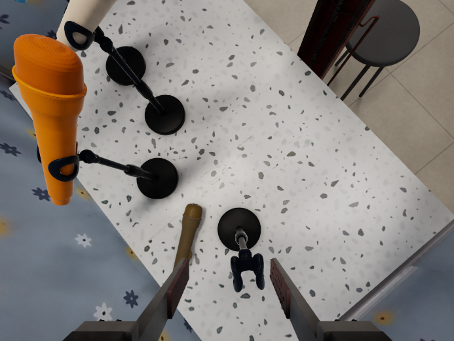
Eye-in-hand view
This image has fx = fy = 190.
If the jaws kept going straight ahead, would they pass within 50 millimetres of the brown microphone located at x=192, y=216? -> No
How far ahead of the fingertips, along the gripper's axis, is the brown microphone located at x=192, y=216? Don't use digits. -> Two hundred eighty-seven millimetres
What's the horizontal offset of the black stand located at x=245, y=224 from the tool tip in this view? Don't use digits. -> Right: thirty-nine millimetres
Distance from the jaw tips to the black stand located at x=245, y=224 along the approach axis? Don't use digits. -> Three hundred seven millimetres
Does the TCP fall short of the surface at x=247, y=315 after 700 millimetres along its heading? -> No
